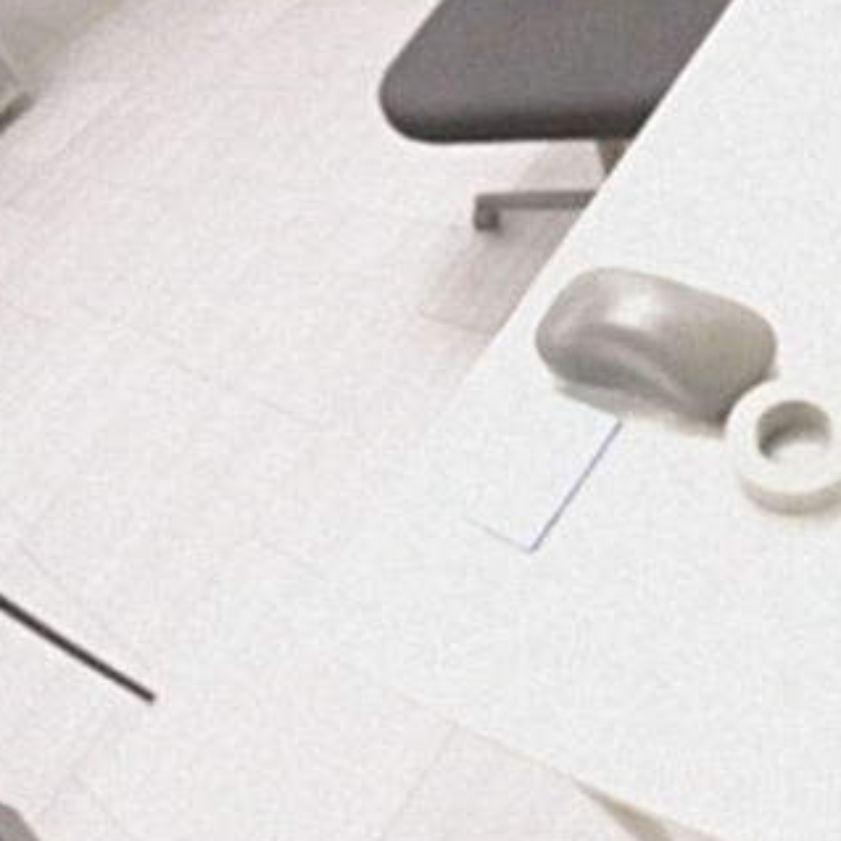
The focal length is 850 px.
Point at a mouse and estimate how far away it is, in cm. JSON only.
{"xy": [652, 354], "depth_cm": 33.4}
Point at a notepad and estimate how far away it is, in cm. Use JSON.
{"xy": [539, 483], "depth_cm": 34.1}
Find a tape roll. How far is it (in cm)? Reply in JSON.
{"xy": [750, 475], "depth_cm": 29.5}
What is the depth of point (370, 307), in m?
1.596
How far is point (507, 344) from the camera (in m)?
0.404
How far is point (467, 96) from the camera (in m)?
1.048
